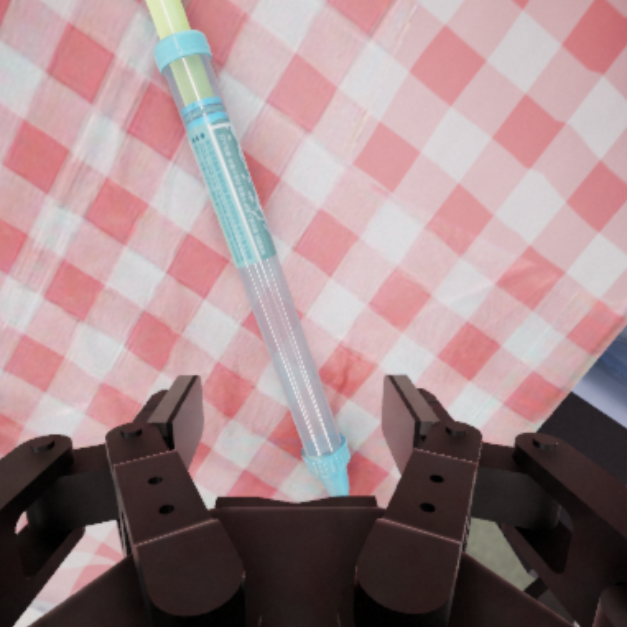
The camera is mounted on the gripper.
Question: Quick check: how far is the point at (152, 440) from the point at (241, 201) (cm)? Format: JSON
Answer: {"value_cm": 18.3}

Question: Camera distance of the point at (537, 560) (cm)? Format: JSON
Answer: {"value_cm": 9.7}

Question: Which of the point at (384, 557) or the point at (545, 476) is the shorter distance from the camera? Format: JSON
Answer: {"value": "point at (384, 557)"}

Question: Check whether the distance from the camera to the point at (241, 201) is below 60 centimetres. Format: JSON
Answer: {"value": true}

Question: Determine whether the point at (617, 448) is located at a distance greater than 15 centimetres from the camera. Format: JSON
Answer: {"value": true}

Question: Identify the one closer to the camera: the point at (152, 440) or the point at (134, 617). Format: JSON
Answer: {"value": "point at (134, 617)"}

